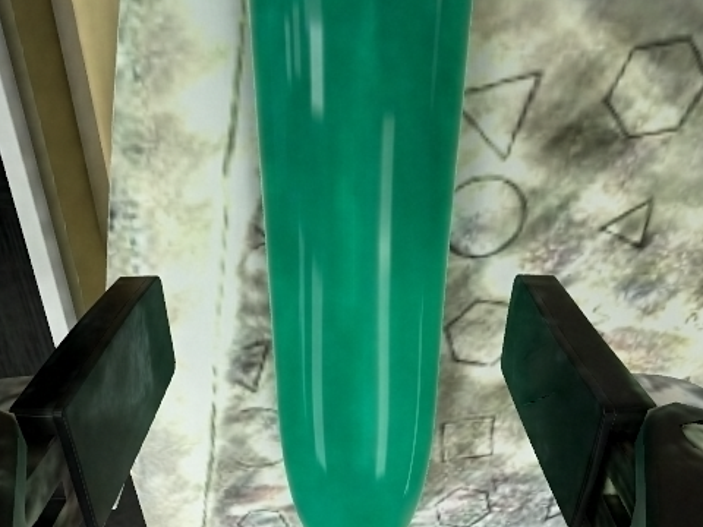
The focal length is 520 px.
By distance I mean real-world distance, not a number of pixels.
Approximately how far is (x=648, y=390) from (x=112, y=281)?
13.5 centimetres

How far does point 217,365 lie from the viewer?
0.17 m

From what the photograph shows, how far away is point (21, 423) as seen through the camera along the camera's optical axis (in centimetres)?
6.1

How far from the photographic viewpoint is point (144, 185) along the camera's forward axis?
0.14 meters

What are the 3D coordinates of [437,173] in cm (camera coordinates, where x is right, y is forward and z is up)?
(1.9, 11.6, 2.0)

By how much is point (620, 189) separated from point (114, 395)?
0.14 meters

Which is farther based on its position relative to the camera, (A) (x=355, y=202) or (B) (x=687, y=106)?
(B) (x=687, y=106)

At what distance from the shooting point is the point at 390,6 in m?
0.10

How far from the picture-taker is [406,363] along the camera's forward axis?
0.454ft

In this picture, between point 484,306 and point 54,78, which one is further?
point 54,78

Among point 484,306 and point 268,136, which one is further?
point 484,306

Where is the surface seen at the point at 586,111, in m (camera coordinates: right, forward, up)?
(0.063, 0.143, 0.041)

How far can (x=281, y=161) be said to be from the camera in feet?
0.37

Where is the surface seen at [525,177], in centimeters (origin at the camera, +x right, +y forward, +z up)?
(4.9, 15.0, 2.4)

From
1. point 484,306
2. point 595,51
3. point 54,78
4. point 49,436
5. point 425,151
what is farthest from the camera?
point 54,78

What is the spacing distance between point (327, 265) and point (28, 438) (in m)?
0.07

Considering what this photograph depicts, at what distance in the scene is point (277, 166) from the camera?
0.377 feet

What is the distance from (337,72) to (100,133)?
0.07 metres

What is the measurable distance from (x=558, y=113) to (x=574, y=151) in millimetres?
12

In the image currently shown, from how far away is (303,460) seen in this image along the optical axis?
152 mm

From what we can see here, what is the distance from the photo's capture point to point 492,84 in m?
0.14

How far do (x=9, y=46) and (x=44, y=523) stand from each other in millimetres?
495

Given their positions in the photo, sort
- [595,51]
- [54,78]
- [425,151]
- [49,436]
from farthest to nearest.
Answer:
[54,78] → [595,51] → [425,151] → [49,436]
